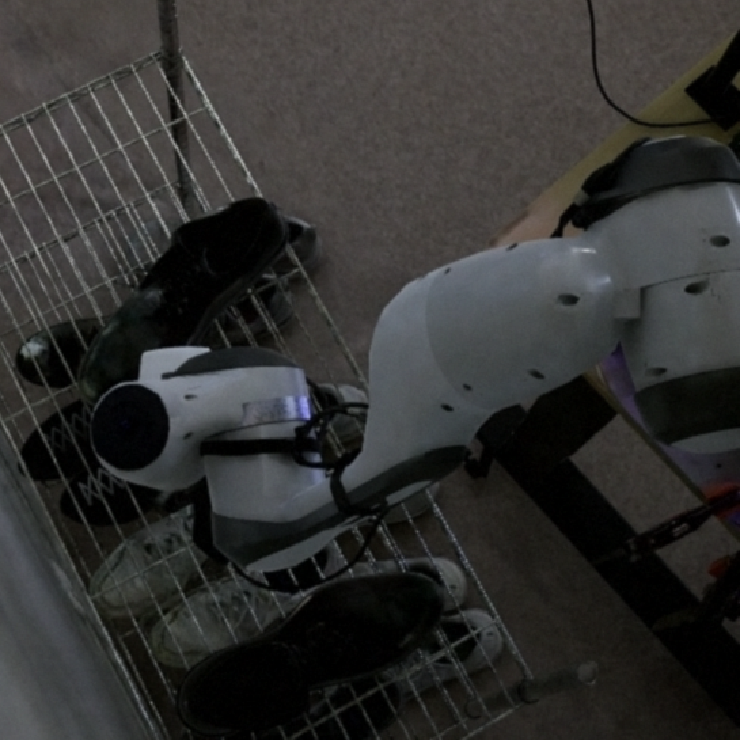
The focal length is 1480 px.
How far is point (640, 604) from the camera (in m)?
2.212
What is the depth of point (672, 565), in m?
2.291
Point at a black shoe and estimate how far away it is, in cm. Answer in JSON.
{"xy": [224, 264], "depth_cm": 176.1}
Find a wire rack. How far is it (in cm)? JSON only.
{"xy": [185, 182], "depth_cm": 226.3}
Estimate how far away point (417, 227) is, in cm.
244.3
